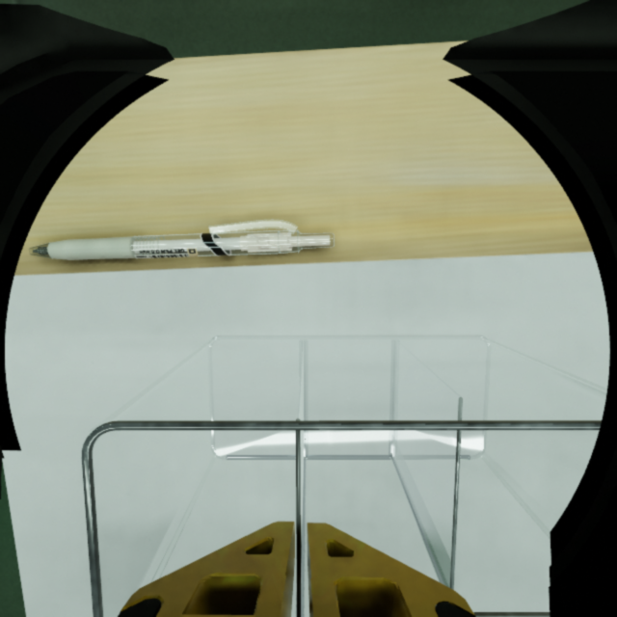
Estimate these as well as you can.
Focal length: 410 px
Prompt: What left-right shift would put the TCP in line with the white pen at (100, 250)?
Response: 96 mm left.

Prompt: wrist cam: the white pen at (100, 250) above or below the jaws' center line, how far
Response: 41 mm up.

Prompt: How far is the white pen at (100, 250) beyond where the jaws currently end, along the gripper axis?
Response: About 120 mm.

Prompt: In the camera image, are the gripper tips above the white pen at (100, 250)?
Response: No.

